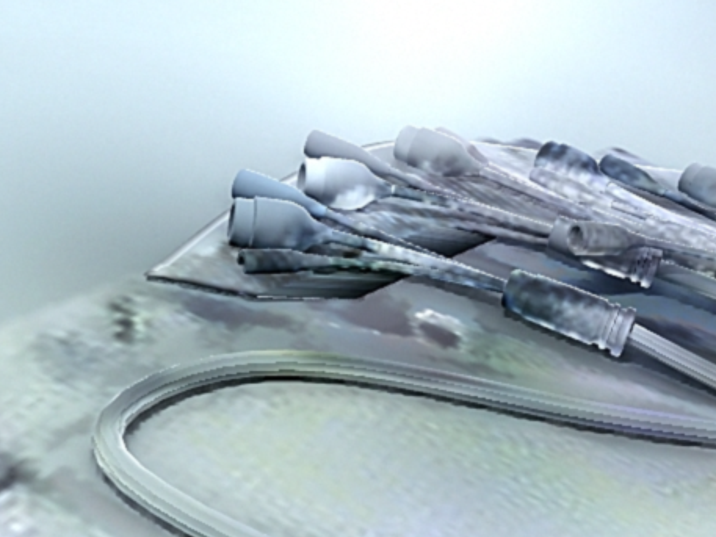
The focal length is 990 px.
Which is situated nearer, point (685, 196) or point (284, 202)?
point (284, 202)

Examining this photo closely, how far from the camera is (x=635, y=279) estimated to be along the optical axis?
36.4 cm

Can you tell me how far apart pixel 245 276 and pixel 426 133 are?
0.457 feet

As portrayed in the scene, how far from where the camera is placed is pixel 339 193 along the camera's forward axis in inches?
14.01

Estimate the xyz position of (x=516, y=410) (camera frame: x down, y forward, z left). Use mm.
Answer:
(39, 274, -43)

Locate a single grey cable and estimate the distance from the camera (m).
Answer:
(649, 342), 0.311 m

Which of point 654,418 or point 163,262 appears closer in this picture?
point 654,418

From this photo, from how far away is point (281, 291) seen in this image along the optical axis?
302 millimetres

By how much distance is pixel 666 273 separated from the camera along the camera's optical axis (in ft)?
1.186

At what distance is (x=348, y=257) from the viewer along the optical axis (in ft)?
1.086

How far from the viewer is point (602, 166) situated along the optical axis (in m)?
0.460

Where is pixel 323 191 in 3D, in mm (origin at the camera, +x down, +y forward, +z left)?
(-28, 354, 12)

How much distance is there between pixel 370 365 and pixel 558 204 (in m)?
0.158

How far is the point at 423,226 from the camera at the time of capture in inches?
14.43

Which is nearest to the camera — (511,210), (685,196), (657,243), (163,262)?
(163,262)

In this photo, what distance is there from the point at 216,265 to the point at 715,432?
0.151 metres

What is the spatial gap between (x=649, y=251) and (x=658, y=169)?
0.460 ft

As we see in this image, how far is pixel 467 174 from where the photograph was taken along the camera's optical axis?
41.0 cm
